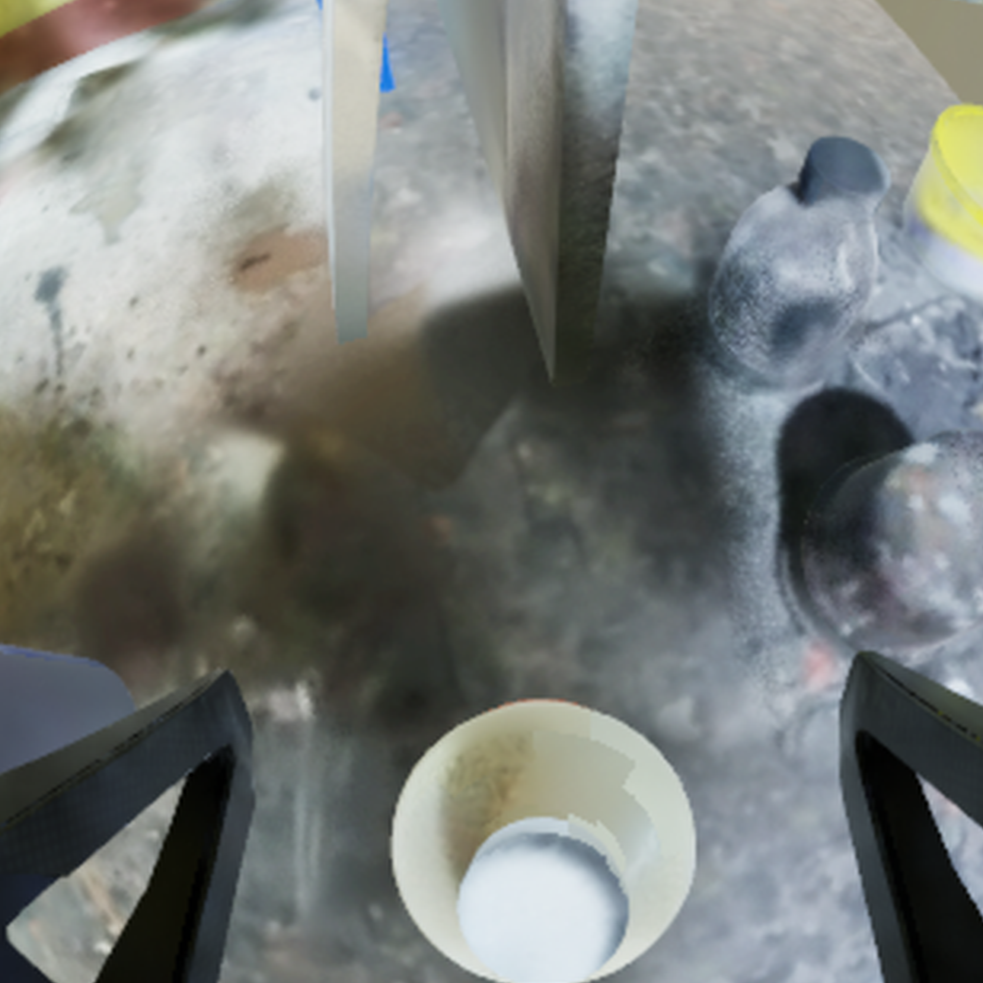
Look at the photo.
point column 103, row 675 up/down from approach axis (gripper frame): down: 10.1 cm
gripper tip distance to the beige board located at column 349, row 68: 17.0 cm
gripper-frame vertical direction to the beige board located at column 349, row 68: up
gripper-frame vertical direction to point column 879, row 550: down
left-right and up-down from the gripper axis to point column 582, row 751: right: 0.9 cm; down: 3.4 cm
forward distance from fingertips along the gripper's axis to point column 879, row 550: 11.6 cm
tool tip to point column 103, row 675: 23.5 cm
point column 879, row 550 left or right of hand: right
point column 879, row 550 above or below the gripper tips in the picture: above
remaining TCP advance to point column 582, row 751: 2.3 cm
